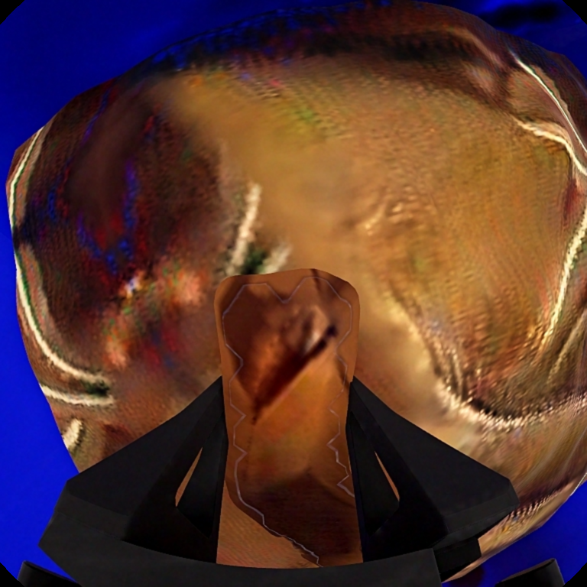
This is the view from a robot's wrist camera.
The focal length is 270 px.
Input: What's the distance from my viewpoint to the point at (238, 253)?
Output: Looks like 12 cm.
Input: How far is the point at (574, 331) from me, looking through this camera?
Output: Approximately 12 cm.
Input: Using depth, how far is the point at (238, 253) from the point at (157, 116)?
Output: Approximately 9 cm.
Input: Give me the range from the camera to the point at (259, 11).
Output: That's 10 cm.
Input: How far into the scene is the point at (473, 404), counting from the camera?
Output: Roughly 12 cm.
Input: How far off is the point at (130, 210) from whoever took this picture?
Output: The depth is 12 cm.
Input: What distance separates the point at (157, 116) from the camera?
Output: Close to 11 cm.
